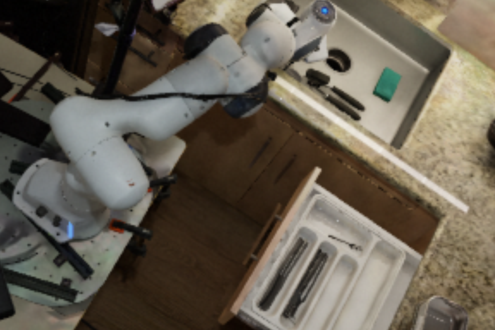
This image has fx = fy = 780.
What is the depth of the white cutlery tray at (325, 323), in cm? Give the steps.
Real size ≈ 30.2 cm
Edges: (280, 252), (379, 310)
Size in the image = sqrt((379 - 280)^2 + (310 - 252)^2) = 115 px
Distance = focal length * real size / size in the image = 780 * 30.2 / 115 = 204.8 cm
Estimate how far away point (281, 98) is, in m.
2.073
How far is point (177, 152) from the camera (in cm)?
204.6
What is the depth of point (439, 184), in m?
2.138
